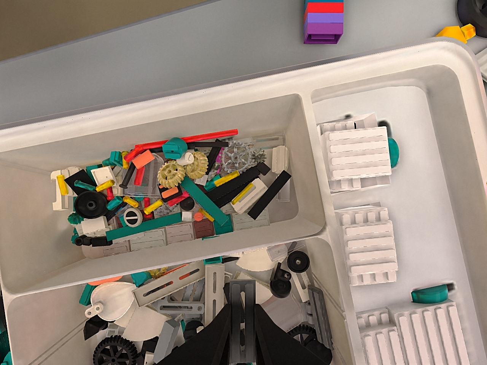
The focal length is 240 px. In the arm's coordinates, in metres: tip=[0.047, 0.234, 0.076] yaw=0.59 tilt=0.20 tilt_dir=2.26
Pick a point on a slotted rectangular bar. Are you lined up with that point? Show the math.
Slotted rectangular bar: at (220, 299)
Where the gripper would land: (244, 276)
Offset right in the picture ~ -0.020 m
Offset up in the picture ~ -0.018 m
Picture right, in the arm's axes = (cos(yaw), sin(yaw)) = (cos(0.59), sin(0.59)) = (0.831, 0.556)
Picture up, in the arm's axes = (-sin(yaw), cos(yaw)) = (-0.556, 0.831)
Move = offset right * picture right + offset up * picture up = -0.020 * (0.831, 0.556) + (-0.018) * (-0.556, 0.831) = (-0.007, -0.026) m
New position = tip + move = (0.047, 0.234) + (-0.007, -0.026) = (0.040, 0.208) m
Length of the move = sqrt((-0.007)**2 + (-0.026)**2) = 0.027 m
Lined up (within 0.02 m)? 0.027 >= 0.02, so no
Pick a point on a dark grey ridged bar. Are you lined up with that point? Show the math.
Dark grey ridged bar: at (317, 295)
Where the gripper would land: (244, 276)
Offset right in the picture ~ 0.059 m
Offset up in the picture ~ -0.009 m
Picture right, in the arm's axes = (cos(yaw), sin(yaw)) = (cos(0.59), sin(0.59)) = (0.831, 0.556)
Picture up, in the arm's axes = (-sin(yaw), cos(yaw)) = (-0.556, 0.831)
Move = offset right * picture right + offset up * picture up = 0.059 * (0.831, 0.556) + (-0.009) * (-0.556, 0.831) = (0.054, 0.025) m
New position = tip + move = (0.047, 0.234) + (0.054, 0.025) = (0.101, 0.259) m
Length of the move = sqrt(0.054**2 + 0.025**2) = 0.060 m
Lined up (within 0.02 m)? 0.060 >= 0.02, so no
